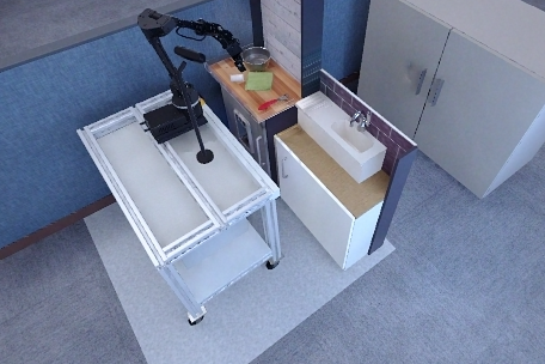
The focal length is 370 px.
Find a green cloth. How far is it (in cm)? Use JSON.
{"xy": [261, 80], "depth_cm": 151.1}
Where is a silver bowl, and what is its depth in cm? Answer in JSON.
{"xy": [256, 54], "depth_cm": 160.1}
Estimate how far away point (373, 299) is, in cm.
153.8
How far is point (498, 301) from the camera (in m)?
1.538
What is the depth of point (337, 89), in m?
1.376
